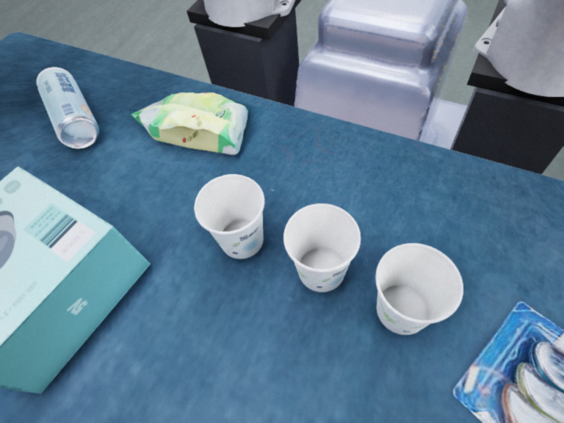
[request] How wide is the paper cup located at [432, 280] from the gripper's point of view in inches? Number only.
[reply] 2.8
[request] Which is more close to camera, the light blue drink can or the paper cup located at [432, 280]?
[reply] paper cup
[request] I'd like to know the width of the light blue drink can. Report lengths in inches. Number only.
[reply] 2.2
